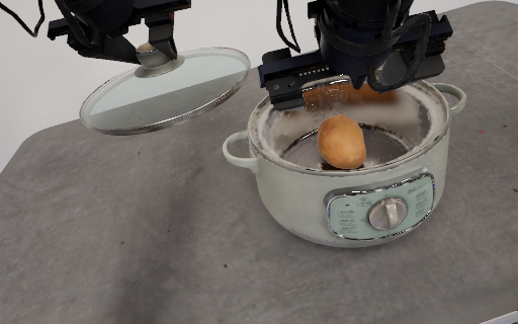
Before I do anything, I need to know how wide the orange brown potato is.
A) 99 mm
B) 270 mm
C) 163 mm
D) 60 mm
D)
